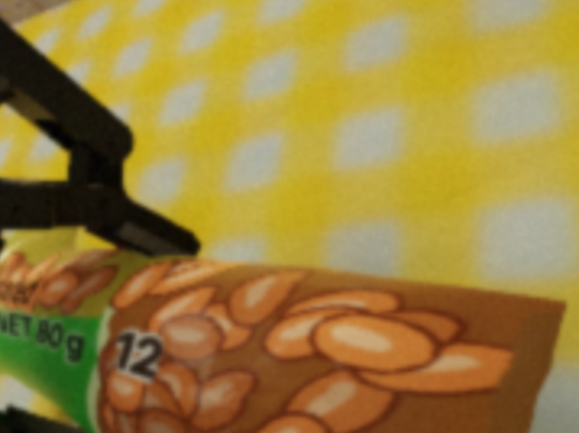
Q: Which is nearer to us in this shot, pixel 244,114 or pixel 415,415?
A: pixel 415,415
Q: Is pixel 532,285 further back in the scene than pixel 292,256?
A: no
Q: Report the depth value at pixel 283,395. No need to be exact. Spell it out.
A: sixteen centimetres
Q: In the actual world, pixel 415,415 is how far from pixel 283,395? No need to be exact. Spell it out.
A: three centimetres
